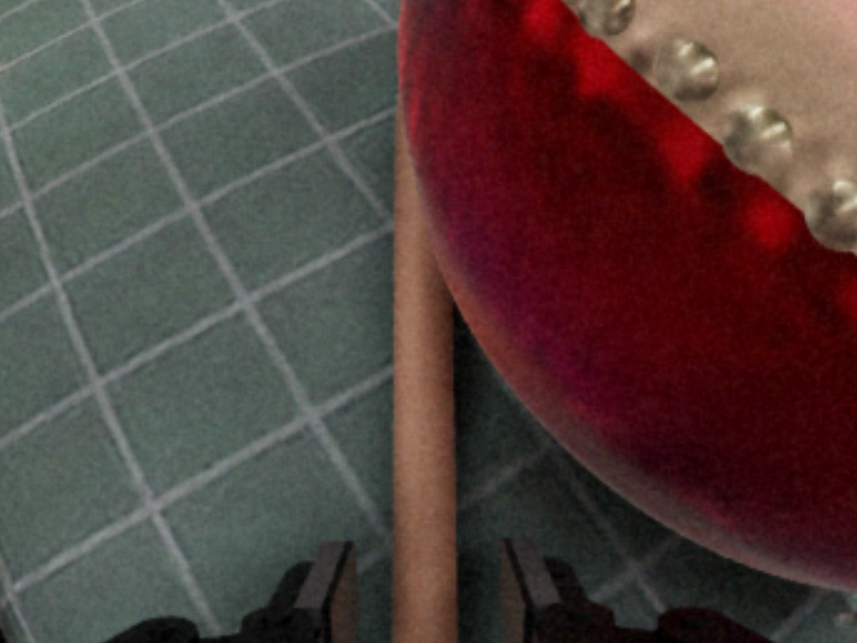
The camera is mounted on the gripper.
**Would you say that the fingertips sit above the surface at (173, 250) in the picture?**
no

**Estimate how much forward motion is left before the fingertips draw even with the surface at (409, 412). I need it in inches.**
0.9 in

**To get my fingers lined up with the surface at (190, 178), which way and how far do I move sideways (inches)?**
left: 3.0 in

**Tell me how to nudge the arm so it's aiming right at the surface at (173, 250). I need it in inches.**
left: 3.0 in; up: 3.0 in

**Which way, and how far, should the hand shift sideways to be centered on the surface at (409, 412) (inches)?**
left: 0.2 in

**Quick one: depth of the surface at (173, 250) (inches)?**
7.8 in

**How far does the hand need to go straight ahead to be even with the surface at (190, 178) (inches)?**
2.8 in

